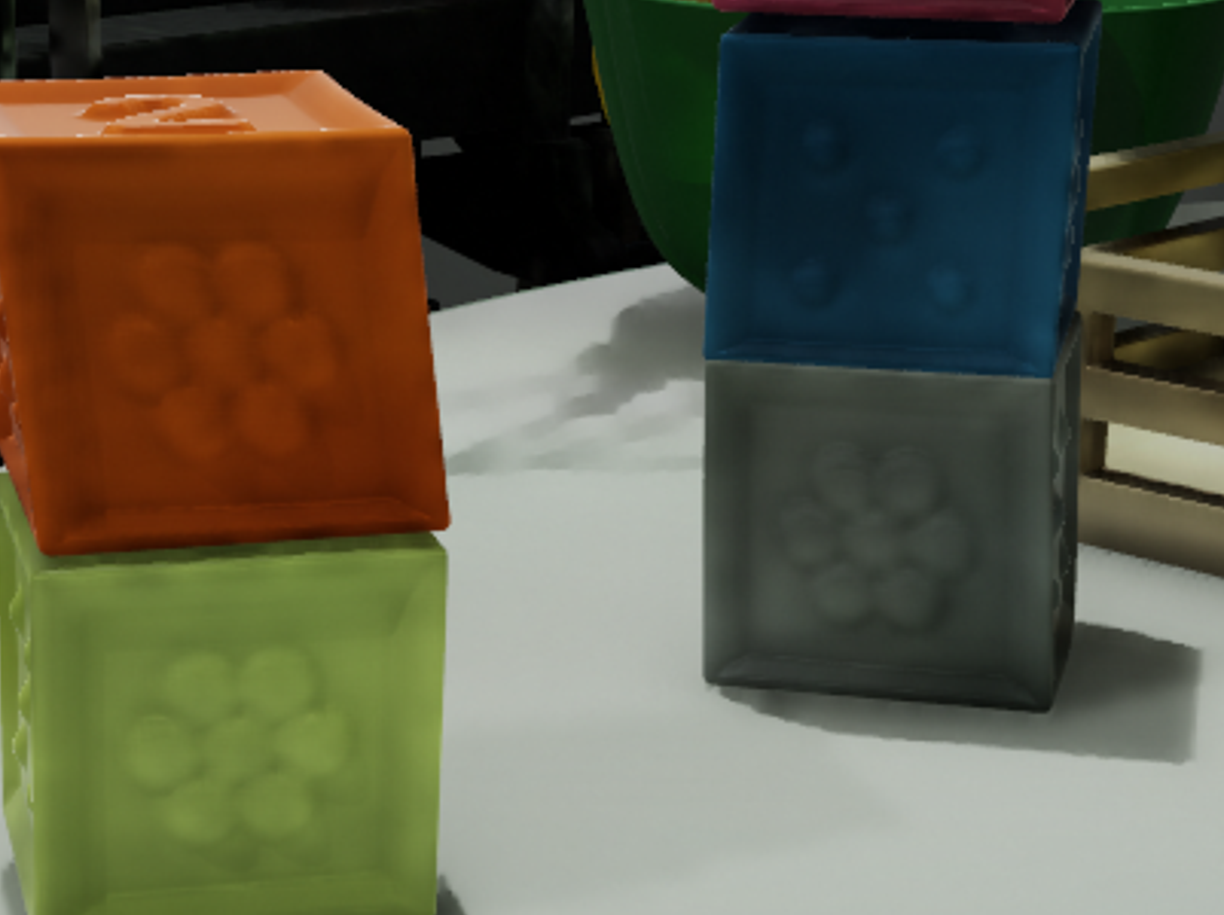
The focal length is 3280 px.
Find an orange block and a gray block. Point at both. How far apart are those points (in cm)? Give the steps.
Orange block: at (288, 349), depth ≈ 41.3 cm
Gray block: at (923, 501), depth ≈ 51.9 cm
Difference across the image ≈ 9.5 cm
Depth difference = 51.9 − 41.3 = 10.6 cm
Total distance = √(difference across the image² + depth difference²) = √(9.5² + 10.6²) = 14.2 cm
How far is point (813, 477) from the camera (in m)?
0.523
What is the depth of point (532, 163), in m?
0.971
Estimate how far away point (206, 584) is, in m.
0.419
